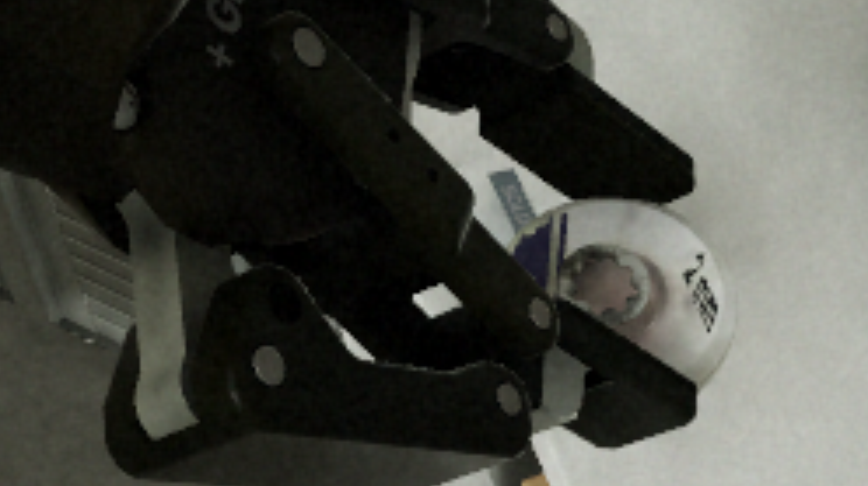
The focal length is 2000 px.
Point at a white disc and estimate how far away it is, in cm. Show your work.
Position in the image: (572, 260)
Edge pixels: (567, 258), (644, 303)
Apparent size = sqrt((644 - 567)**2 + (303 - 258)**2) = 89 px
Physical size ~ 1.6 cm
Depth = focal length * physical size / apparent size = 2000 * 1.6 / 89 = 36.0 cm
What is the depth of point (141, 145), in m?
0.26
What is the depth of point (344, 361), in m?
0.27
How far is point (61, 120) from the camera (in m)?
0.25
